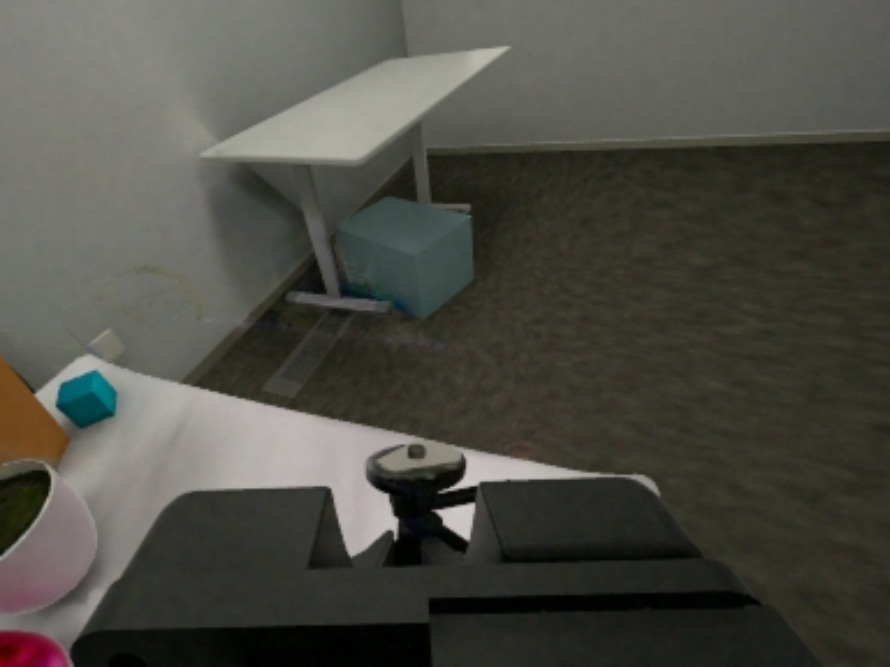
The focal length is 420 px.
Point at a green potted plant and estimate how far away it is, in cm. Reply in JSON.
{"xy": [24, 540], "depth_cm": 27.8}
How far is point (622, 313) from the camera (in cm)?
148.2
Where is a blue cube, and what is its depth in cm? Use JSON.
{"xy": [75, 399], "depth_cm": 45.0}
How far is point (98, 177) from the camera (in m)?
1.20
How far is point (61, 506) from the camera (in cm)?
30.7
